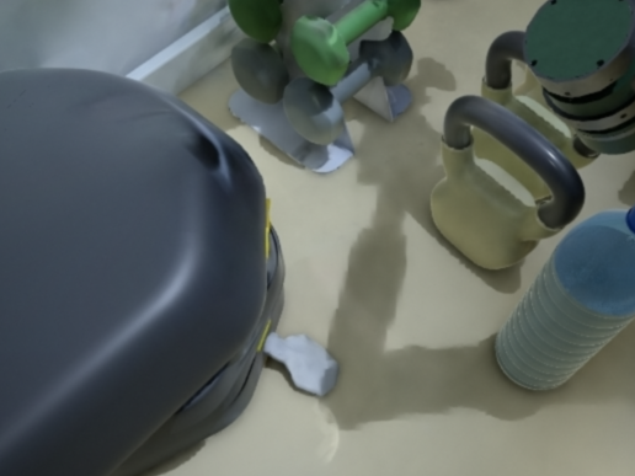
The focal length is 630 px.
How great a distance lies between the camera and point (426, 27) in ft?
3.55

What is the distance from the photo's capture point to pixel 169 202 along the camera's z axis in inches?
22.36

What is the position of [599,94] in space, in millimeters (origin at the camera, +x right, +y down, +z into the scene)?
(168, -85, 379)

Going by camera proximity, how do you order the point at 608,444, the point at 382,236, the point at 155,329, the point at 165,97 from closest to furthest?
the point at 155,329 → the point at 165,97 → the point at 608,444 → the point at 382,236

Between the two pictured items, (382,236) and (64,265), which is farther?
(382,236)

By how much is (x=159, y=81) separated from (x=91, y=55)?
0.12 m

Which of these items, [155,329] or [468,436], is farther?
[468,436]

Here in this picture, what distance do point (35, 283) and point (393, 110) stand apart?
2.027 feet

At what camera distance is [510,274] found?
831mm

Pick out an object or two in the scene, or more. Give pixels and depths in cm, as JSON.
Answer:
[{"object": "green dumbbell", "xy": [330, 53], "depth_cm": 75.6}, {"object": "yellow kettlebell", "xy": [490, 238], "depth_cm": 78.6}, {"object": "water bottle", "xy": [566, 294], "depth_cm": 57.4}]

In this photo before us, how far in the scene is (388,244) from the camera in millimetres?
853

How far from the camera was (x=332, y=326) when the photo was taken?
78.7 cm

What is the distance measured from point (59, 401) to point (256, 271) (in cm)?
21.0

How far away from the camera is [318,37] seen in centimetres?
75.2

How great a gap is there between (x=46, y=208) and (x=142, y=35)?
41.2cm

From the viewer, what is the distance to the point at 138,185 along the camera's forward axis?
22.73 inches

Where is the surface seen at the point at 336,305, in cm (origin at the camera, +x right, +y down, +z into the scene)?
(2.4, 8.7, 80.2)

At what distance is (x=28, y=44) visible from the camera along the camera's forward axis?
0.76 meters
